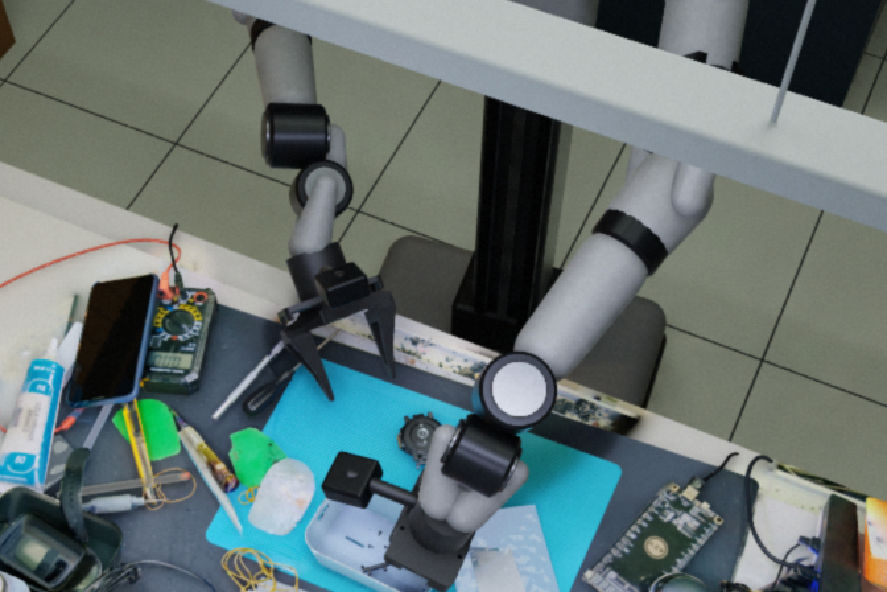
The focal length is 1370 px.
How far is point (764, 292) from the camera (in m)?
2.44
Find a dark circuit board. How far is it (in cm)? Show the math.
Pixel: (681, 539)
Endpoints: (646, 504), (700, 549)
Apparent span = √((700 - 646)² + (549 - 504)²) = 70 px
Physical span ≈ 6.8 cm
Depth = focal length × physical span / apparent span = 1370 × 6.8 / 70 = 133.1 cm
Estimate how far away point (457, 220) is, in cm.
252.3
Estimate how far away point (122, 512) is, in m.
1.35
